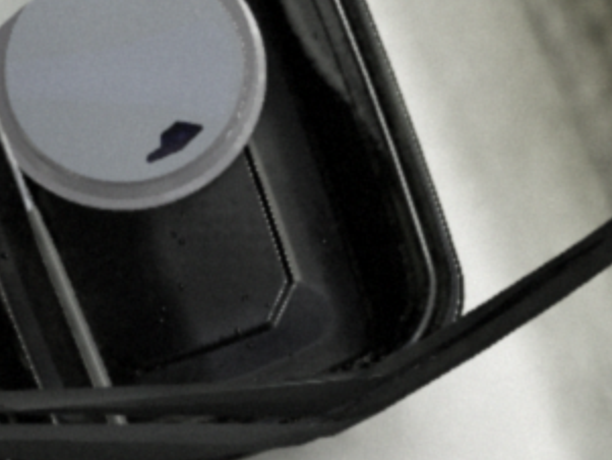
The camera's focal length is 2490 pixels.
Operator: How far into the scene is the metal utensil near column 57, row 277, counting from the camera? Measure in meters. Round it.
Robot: 0.74
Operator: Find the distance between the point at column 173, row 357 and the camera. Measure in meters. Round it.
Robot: 0.78
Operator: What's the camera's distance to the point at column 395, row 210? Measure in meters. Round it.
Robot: 0.76
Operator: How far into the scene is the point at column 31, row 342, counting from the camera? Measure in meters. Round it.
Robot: 0.78
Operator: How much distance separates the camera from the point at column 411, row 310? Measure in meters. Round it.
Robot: 0.75
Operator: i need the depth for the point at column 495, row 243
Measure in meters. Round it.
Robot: 0.80
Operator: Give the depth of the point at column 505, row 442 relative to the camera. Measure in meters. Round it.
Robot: 0.78
